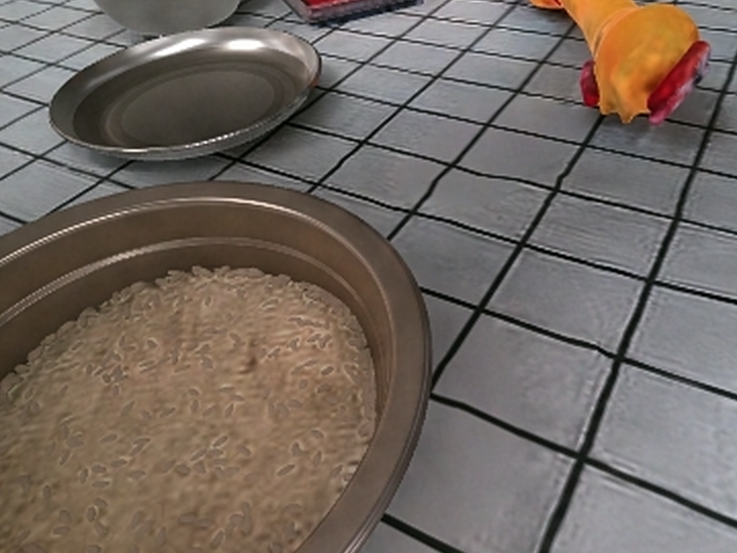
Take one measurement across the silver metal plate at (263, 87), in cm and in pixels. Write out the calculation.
Actual span ≈ 13.9 cm
Edges: (49, 122), (320, 68)
Span in pixels = √((320 − 49)² + (122 − 68)²) = 276 px
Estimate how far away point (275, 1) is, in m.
0.37
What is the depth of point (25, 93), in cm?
29.7
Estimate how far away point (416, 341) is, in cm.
10.7
